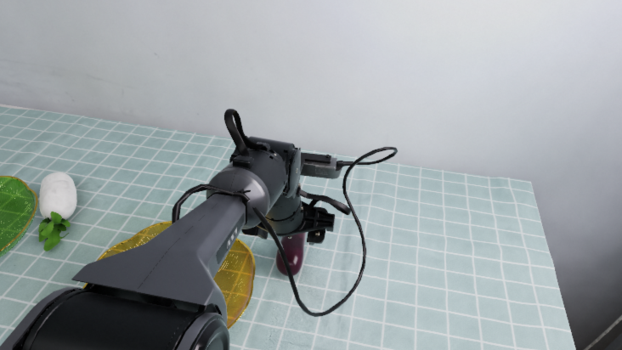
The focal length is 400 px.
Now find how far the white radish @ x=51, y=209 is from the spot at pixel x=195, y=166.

About 26.4 centimetres.

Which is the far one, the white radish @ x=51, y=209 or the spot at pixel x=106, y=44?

The spot at pixel x=106, y=44.

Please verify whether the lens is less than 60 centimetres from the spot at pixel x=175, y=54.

Nope.

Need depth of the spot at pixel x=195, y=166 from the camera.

About 86.1 centimetres.

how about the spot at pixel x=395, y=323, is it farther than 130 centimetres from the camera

Nope.

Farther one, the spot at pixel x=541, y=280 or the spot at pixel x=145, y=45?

The spot at pixel x=145, y=45.

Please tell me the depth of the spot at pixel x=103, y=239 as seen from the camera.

About 70.5 centimetres.

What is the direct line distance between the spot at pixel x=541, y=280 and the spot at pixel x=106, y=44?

About 95.6 centimetres.

